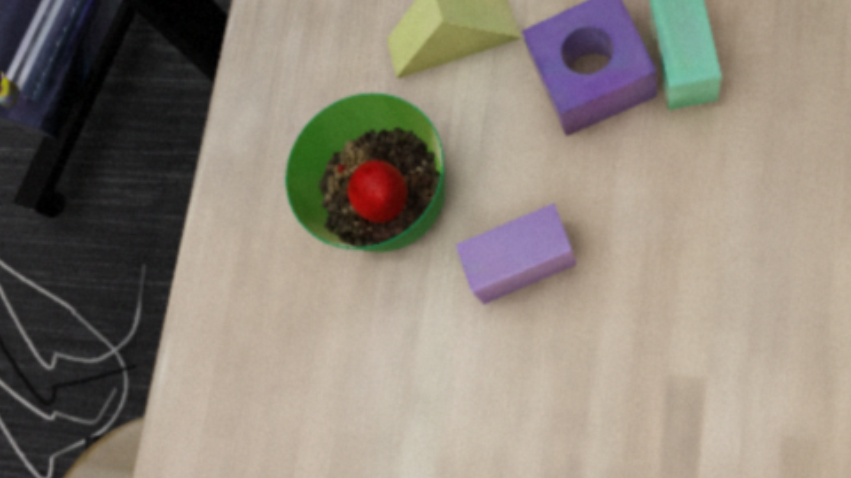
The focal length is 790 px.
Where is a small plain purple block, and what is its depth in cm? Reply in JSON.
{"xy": [543, 243], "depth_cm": 55.0}
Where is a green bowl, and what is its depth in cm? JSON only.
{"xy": [302, 195], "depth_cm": 58.9}
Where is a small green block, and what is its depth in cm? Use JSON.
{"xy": [688, 82], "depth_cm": 55.6}
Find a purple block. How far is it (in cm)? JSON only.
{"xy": [619, 39], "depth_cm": 56.9}
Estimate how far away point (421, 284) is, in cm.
59.8
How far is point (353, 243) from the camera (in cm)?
59.0
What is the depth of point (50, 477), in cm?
169.4
